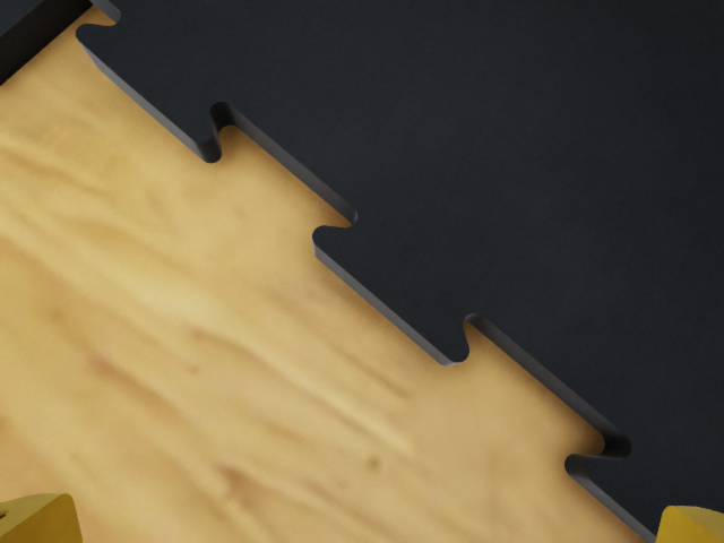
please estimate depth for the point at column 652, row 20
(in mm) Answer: 217
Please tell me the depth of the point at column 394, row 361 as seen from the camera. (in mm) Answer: 199
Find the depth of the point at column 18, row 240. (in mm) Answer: 208
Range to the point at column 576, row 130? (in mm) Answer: 202
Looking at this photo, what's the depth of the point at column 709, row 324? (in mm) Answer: 186
